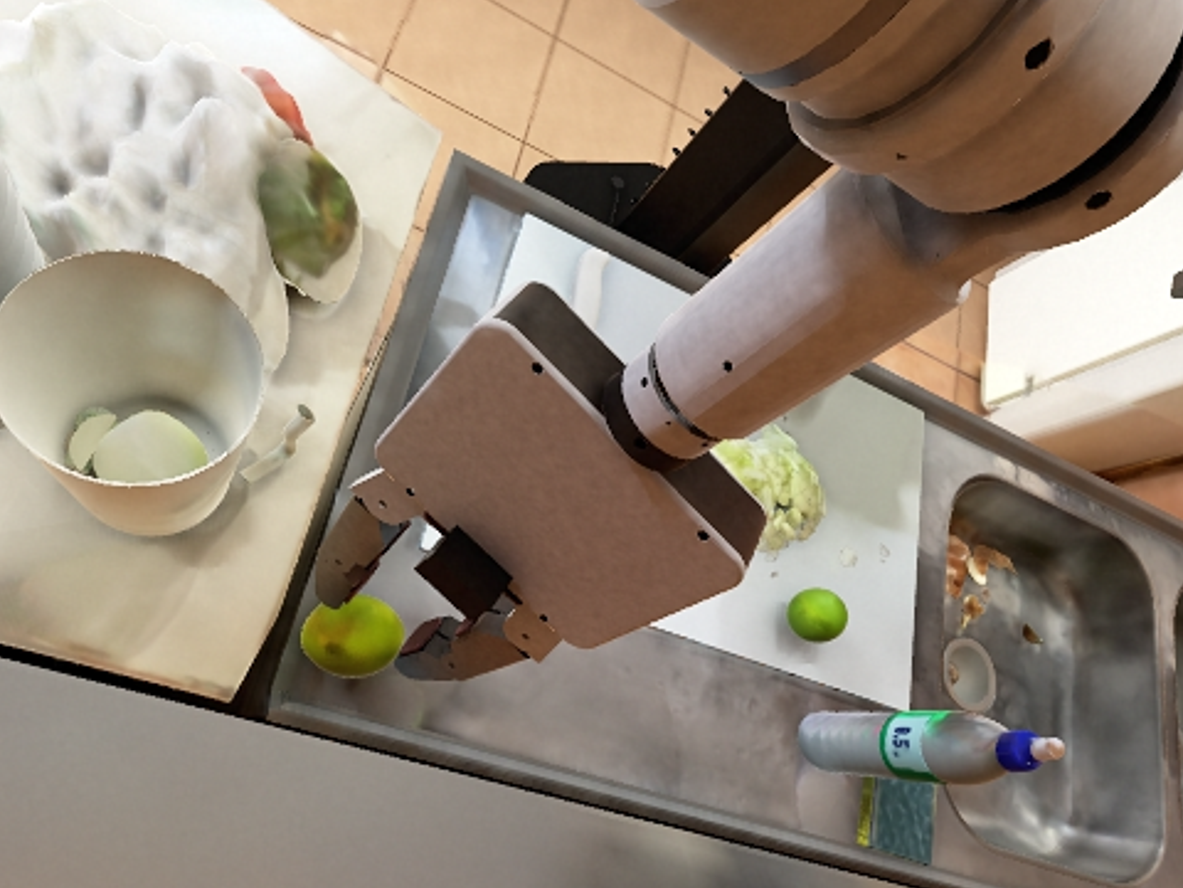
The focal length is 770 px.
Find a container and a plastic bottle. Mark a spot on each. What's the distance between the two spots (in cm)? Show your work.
Container: at (85, 353), depth ≈ 47.3 cm
Plastic bottle: at (930, 741), depth ≈ 59.5 cm
Difference across the image ≈ 64.3 cm
Depth difference = 59.5 - 47.3 = 12.2 cm
Total distance = √(difference across the image² + depth difference²) = √(64.3² + 12.2²) = 65.4 cm
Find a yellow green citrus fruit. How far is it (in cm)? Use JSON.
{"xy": [341, 649], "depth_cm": 53.3}
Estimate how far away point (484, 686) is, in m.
0.632
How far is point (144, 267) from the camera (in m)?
0.418
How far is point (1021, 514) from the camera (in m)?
1.003
